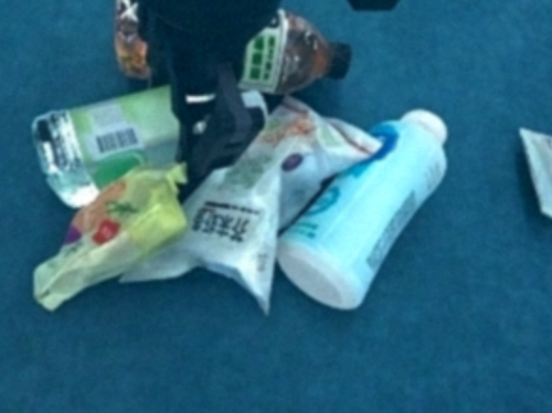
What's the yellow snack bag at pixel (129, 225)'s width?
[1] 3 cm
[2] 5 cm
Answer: [2]
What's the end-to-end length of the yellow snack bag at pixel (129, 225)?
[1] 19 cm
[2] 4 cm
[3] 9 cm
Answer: [3]
